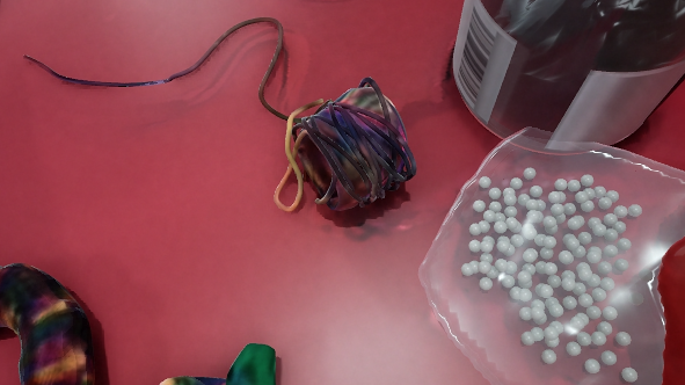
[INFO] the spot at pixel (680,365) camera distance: 6 inches
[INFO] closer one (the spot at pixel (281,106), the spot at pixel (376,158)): the spot at pixel (376,158)
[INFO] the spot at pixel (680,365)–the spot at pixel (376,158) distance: 4 inches
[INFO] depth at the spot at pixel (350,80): 9 inches
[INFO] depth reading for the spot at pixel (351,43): 10 inches
